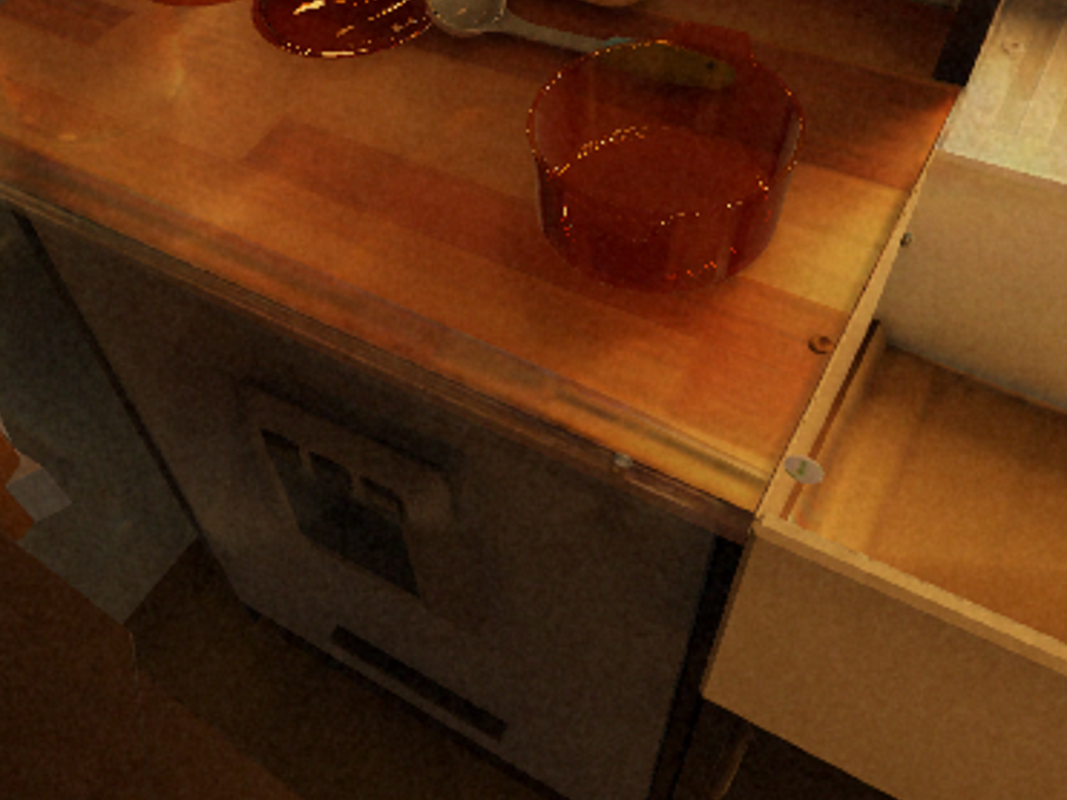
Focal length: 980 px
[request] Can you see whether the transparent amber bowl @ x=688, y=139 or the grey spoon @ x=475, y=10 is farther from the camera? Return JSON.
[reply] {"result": "grey spoon"}
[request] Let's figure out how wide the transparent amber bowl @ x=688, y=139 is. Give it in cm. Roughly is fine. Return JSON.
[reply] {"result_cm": 8}
